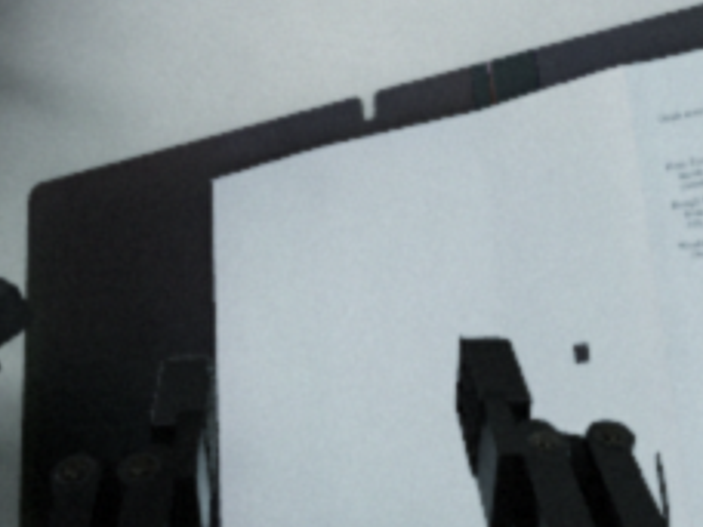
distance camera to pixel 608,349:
0.33 m.
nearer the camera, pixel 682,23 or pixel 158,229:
Pixel 682,23.
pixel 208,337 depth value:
0.42 m.
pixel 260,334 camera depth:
0.41 m.
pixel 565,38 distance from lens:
0.37 m.
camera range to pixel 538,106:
0.36 m.
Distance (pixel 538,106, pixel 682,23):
0.06 m.
